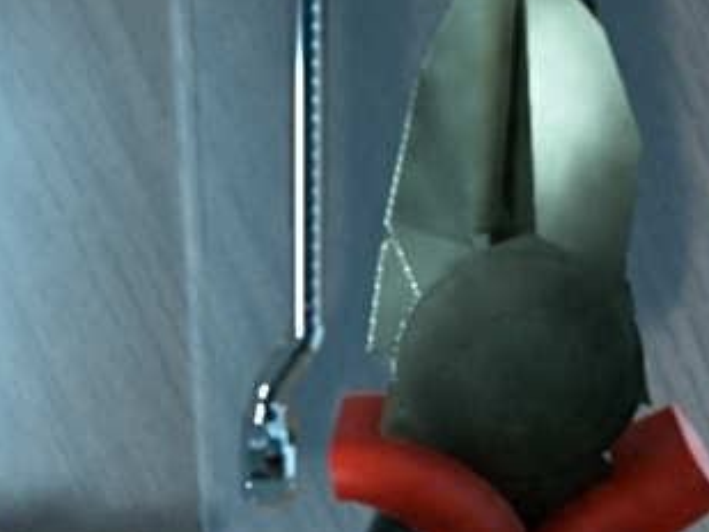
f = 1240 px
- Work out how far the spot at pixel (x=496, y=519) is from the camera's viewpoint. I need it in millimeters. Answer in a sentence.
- The camera is separated from the spot at pixel (x=496, y=519) by 70 millimeters.
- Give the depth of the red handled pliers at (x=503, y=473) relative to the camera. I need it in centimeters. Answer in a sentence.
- The red handled pliers at (x=503, y=473) sits 7.2 centimeters from the camera.
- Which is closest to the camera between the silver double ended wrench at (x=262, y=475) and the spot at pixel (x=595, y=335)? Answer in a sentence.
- Between the silver double ended wrench at (x=262, y=475) and the spot at pixel (x=595, y=335), the one closer to the camera is the spot at pixel (x=595, y=335).
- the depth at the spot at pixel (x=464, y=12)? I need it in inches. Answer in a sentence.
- The z-distance from the camera to the spot at pixel (x=464, y=12) is 2.6 inches.
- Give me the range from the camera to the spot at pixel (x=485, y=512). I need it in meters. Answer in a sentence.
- From the viewpoint of this photo, the spot at pixel (x=485, y=512) is 0.070 meters away.
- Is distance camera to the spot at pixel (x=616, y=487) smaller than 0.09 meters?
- yes
